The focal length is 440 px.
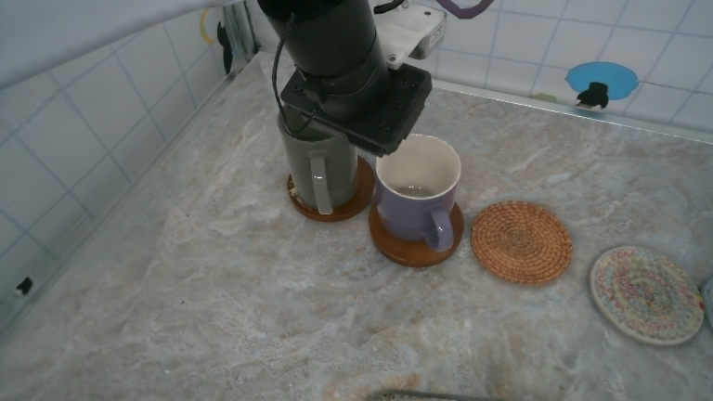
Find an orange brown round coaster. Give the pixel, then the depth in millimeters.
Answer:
(508, 249), 482 millimeters

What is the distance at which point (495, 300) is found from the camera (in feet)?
1.485

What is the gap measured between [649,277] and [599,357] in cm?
10.8

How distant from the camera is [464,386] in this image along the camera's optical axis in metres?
0.403

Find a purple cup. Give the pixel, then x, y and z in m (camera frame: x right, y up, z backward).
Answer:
[417,165], at (0.069, 0.040, -0.499)

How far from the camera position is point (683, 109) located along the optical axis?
60.1cm

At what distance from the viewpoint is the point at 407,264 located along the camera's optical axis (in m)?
0.476

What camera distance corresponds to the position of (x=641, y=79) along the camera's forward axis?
1.943 feet

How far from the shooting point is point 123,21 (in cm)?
12.1

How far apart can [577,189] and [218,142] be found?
473 millimetres

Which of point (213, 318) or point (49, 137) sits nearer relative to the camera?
point (213, 318)

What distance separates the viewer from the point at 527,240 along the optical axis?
48.7 centimetres

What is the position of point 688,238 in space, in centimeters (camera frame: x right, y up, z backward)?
(36.8, -4.2, -48.6)

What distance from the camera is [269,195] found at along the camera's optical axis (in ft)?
1.807

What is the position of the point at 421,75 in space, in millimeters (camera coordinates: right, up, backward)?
(47, 91, -319)

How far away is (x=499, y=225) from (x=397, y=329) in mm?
171

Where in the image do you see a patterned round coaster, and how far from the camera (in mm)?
(628, 295), 441 mm

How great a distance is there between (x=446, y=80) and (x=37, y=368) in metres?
0.645

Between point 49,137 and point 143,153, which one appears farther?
point 143,153

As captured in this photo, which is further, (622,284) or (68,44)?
(622,284)
